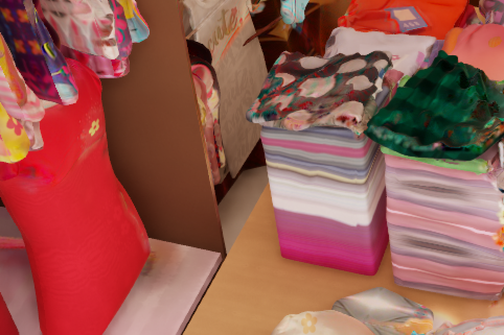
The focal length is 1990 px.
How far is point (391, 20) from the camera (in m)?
3.610
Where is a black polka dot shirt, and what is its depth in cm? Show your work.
Pixel: (331, 84)
Edges: (261, 89), (393, 64)
Size in pixels = sqrt((393 - 261)^2 + (89 - 64)^2) = 134 px
Physical size: about 21.6 cm
Distance = focal length * physical size / size in pixels = 1990 * 21.6 / 134 = 320.8 cm
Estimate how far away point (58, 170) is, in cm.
324.3
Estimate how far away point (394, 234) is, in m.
3.227
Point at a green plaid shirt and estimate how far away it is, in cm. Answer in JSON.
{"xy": [438, 114], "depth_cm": 308.5}
